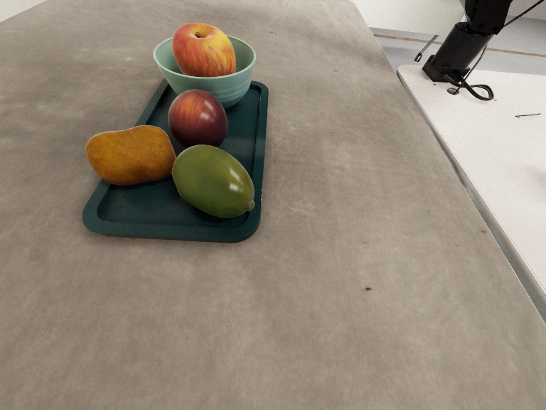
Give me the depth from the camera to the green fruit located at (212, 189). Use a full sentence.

The range from the camera to the green fruit located at (212, 189) is 14.6 centimeters.

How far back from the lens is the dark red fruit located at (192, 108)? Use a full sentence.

The dark red fruit located at (192, 108) appears at a camera distance of 18.1 centimeters.

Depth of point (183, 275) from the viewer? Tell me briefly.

By my estimate, point (183, 275) is 16.0 centimeters from the camera.

